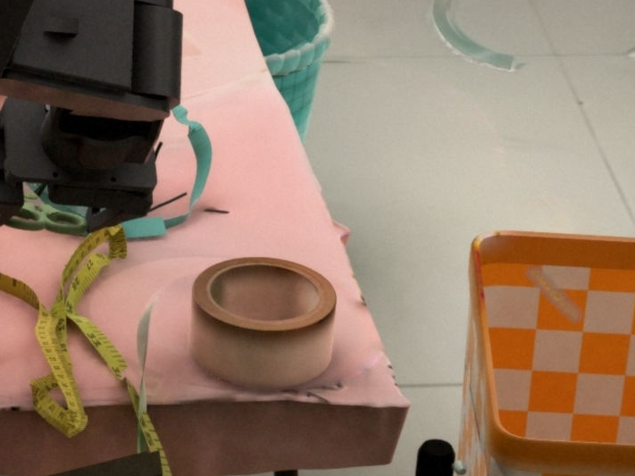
- Is the turquoise strip at pixel x=202, y=140 less than 4 m out from the lens? Reply YES or NO.
= YES
- If I'm looking through this camera, how far away is the brown tape roll at pixel x=267, y=306? (in meters) Just the number.
= 2.71
- The point at x=634, y=172 or the yellow measuring tape at pixel x=76, y=421: which one is nearer the camera?
= yellow measuring tape at pixel x=76, y=421
- Looking at this photo, what's the depth of the green handled scissors at pixel x=46, y=221? (in meters) Just the number.
= 2.62
- Is the point at x=602, y=209 more distant from the camera than 7 m? Reply YES or NO.
= NO
- Quick one: depth of the point at x=320, y=425? (in meters) Just the number.
= 2.64
- In three-dimensional space, how far apart are the green handled scissors at pixel x=46, y=221 and the brown tape roll at pixel x=267, y=306? (in meters) Just the number.
= 0.19
- Give the depth of the point at x=157, y=378 relative to the camera. (in meters) Just the number.
= 2.64
